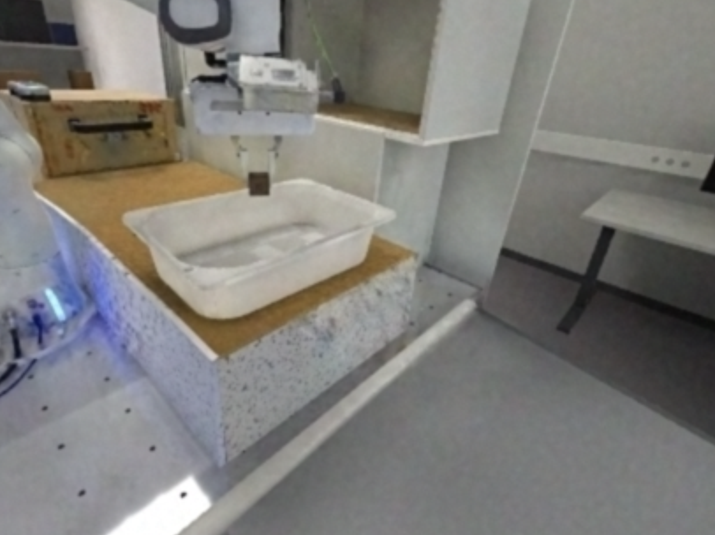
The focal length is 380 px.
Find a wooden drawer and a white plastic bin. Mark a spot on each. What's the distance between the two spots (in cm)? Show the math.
Wooden drawer: pixel (90, 146), depth ~ 116.2 cm
White plastic bin: pixel (317, 227), depth ~ 87.7 cm
Gap across the image ~ 75.7 cm
Depth gap = 116.2 - 87.7 = 28.5 cm
Total distance = sqrt(gap across the image**2 + depth gap**2) = sqrt(75.7**2 + 28.5**2) = 80.9 cm
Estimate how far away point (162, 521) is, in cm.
49.2
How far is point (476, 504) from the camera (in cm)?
54.0
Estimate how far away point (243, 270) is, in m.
0.507
